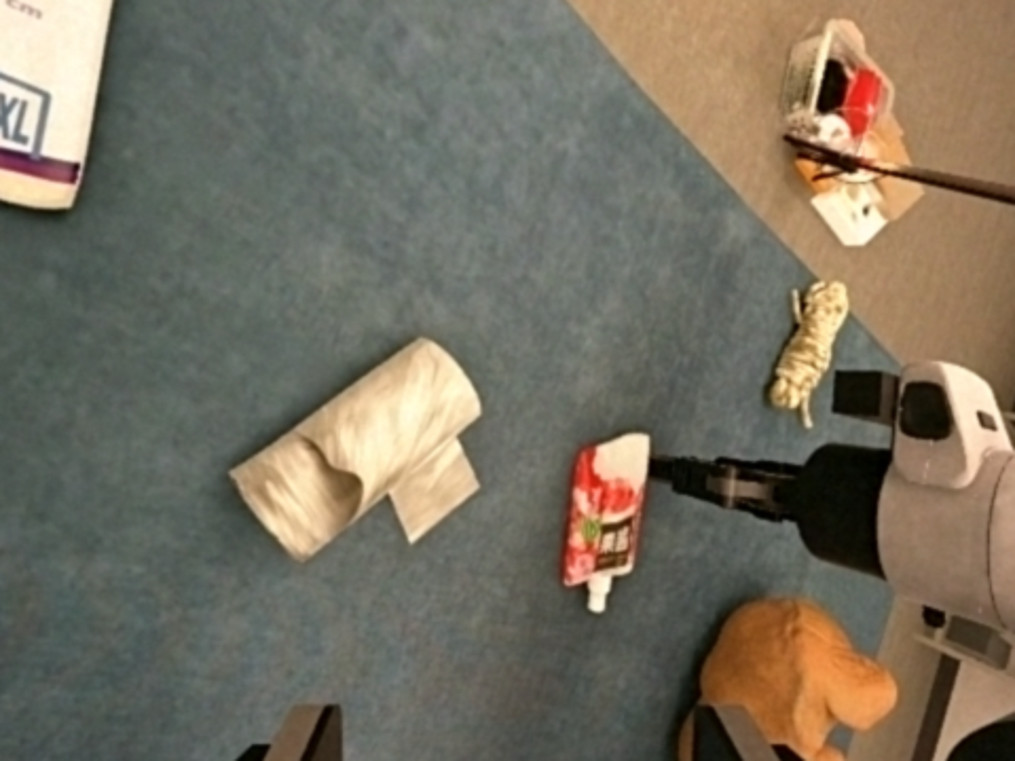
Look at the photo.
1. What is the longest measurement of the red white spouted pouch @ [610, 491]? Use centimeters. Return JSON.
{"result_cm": 13.8}
